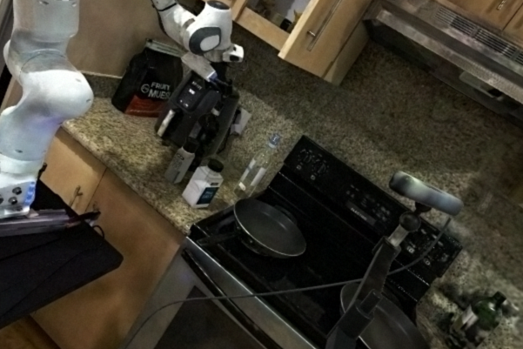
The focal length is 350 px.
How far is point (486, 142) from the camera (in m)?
1.345
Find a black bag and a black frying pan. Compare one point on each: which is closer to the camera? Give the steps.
Black bag: pixel (146, 85), depth: about 153.2 cm
Black frying pan: pixel (263, 231), depth: about 118.3 cm
Depths: 118.3 < 153.2
Closer: black frying pan
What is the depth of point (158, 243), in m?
1.185
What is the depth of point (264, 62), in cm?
161.5
